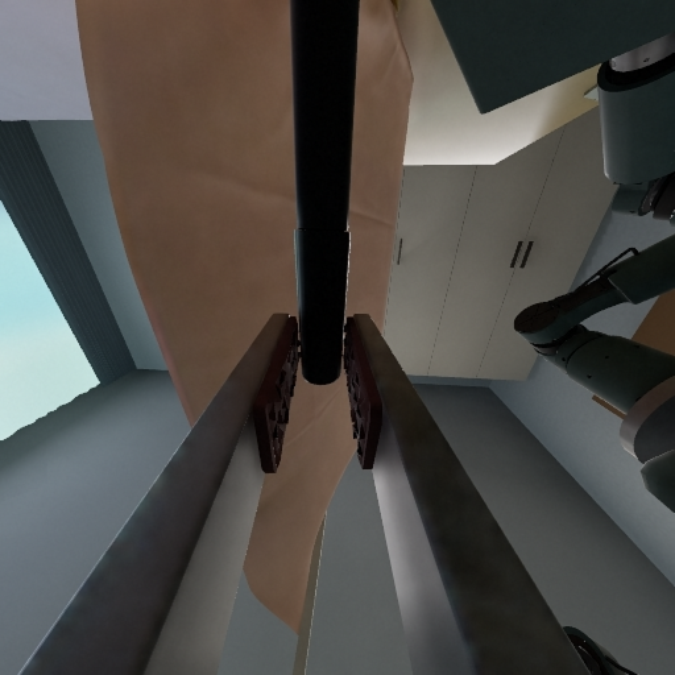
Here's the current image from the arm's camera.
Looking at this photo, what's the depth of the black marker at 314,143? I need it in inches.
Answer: 1.7 inches.
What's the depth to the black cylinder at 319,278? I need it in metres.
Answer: Looks like 0.055 metres.
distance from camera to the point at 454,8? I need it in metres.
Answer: Close to 0.111 metres.
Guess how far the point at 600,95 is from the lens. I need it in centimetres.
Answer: Depth: 12.5 centimetres.
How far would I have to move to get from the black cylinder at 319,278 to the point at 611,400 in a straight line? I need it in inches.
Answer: About 18.9 inches.
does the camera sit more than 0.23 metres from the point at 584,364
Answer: yes
